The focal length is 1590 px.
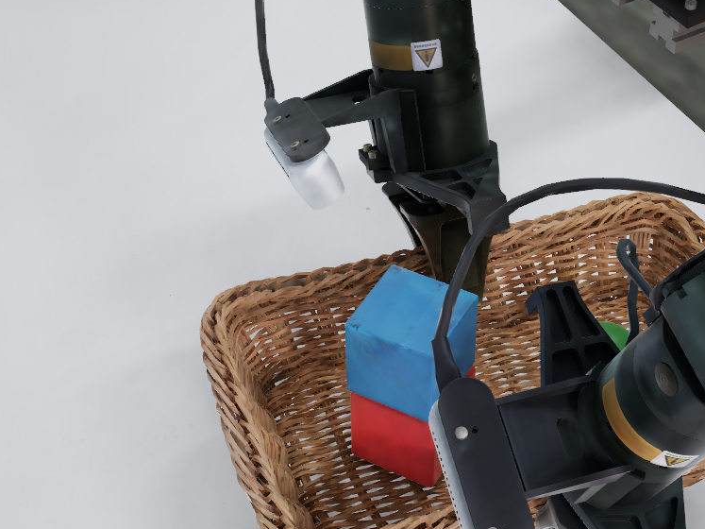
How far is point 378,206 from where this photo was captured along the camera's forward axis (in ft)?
3.555

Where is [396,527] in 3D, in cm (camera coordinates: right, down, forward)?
(2.1, 12.7, 76.8)

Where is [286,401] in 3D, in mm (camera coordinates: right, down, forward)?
(-37, 76, 885)

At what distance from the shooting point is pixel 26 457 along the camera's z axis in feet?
3.049

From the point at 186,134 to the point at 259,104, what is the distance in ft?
0.201

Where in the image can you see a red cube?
[379, 441]

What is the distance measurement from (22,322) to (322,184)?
0.947 ft

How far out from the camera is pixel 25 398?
96.2 cm

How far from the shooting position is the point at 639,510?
71.7 centimetres

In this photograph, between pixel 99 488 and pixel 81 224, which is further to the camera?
pixel 81 224

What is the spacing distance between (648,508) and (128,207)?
487mm

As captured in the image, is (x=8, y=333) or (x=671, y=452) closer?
(x=671, y=452)

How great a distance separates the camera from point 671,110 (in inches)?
45.54

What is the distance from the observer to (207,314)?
867mm

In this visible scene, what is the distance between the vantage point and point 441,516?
0.770 m

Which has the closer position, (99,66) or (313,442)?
(313,442)

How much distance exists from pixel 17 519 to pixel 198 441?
0.372 feet

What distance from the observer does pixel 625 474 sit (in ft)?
2.213
